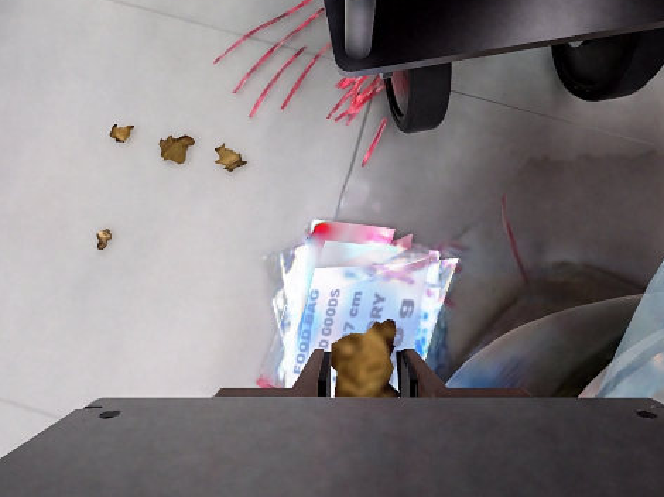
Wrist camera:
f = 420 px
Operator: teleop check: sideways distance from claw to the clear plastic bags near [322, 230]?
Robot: Left 0.044 m.
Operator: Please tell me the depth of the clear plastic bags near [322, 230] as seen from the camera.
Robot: About 0.594 m.
